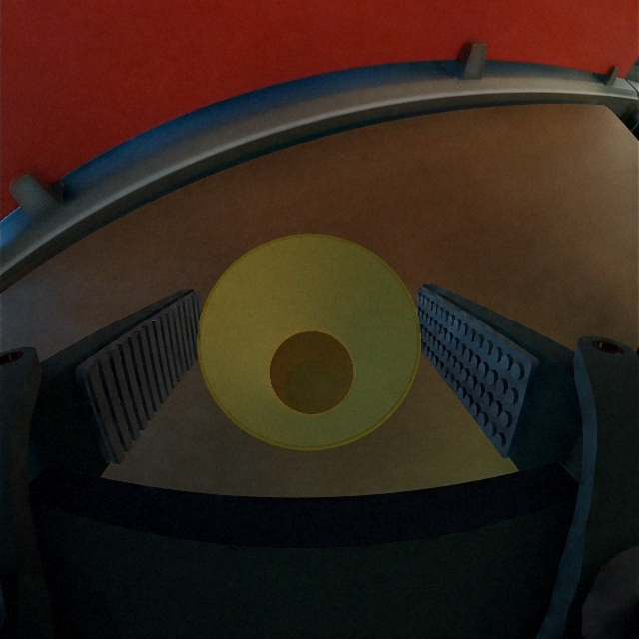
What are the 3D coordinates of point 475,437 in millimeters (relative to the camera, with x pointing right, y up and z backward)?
(159, -120, -295)

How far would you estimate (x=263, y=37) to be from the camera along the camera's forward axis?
0.277m

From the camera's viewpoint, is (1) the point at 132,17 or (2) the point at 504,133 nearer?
(1) the point at 132,17

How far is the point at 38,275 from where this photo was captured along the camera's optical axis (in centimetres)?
34.7

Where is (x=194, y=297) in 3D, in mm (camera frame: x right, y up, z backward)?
(-42, 8, -105)

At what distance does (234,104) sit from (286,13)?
0.151 m

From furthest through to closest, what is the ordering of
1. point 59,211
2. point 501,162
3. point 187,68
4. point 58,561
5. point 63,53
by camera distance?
1. point 501,162
2. point 59,211
3. point 187,68
4. point 63,53
5. point 58,561

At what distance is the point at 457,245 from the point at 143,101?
40.9cm

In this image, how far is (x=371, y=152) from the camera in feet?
1.329

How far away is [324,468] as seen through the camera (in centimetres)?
28.7

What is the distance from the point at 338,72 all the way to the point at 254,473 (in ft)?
1.770

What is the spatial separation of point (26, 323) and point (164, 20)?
0.407 meters

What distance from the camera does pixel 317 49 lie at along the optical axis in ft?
1.042

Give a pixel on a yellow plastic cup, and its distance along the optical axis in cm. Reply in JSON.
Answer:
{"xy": [311, 343], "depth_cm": 19.1}

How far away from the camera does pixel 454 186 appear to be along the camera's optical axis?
0.391m

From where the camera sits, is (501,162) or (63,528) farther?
(501,162)

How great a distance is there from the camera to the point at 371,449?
29.3cm

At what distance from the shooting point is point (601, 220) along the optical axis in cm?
39.0
